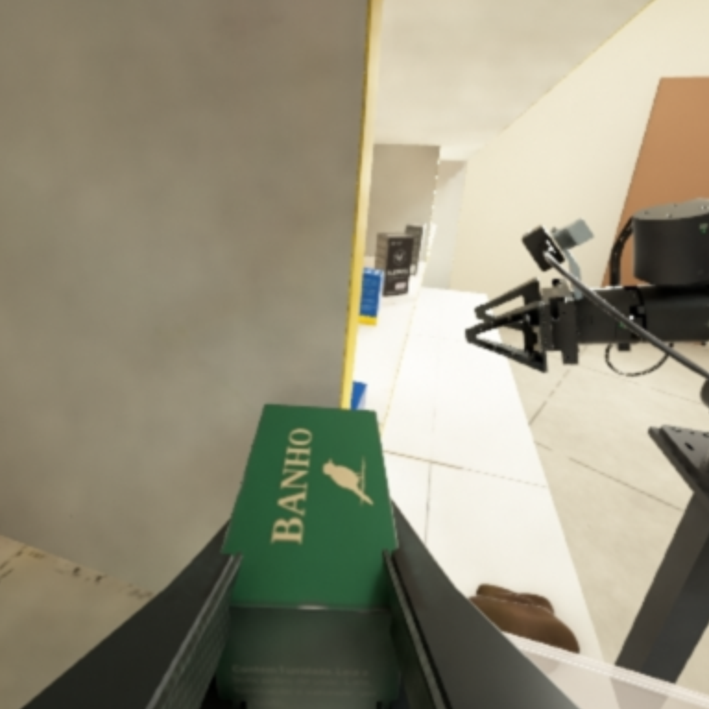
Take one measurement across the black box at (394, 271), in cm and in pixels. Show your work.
True size ~ 11.5 cm
Edges: (394, 233), (394, 295)
Size in the image = 295 - 233 = 62 px
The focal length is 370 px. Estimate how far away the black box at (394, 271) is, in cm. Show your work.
Distance = focal length * true size / size in the image = 370 * 11.5 / 62 = 68.6 cm
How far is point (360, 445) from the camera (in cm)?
9.1
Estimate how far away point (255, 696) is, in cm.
6.4
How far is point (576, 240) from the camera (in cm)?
34.6
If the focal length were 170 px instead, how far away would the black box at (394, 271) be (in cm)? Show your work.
Distance = focal length * true size / size in the image = 170 * 11.5 / 62 = 31.5 cm
